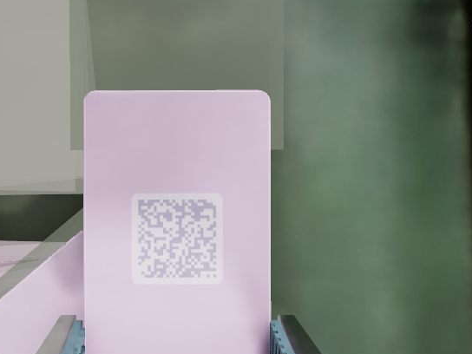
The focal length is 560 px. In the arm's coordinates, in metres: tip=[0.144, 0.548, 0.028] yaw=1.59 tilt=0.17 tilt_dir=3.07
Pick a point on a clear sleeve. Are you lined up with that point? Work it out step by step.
Clear sleeve: pixel (9, 278)
Going straight down, the gripper lands at: (174, 322)
Offset right in the picture ≈ -0.059 m
Offset up in the picture ≈ 0.016 m
Picture right, in the arm's axes = (cos(yaw), sin(yaw)) = (cos(1.59), sin(1.59)) = (-0.019, 1.000)
Picture up, in the arm's axes = (-sin(yaw), cos(yaw)) = (-1.000, -0.019)
Move = offset right × picture right + offset up × picture up = -0.059 × (-0.019, 1.000) + 0.016 × (-1.000, -0.019) = (-0.015, -0.059) m
Goal = tip + move = (0.144, 0.548) + (-0.015, -0.059) = (0.129, 0.489) m
Length of the move = √((-0.015)² + (-0.059)²) = 0.061 m
Lined up (within 0.02 m)? 0.061 ≥ 0.02, so no
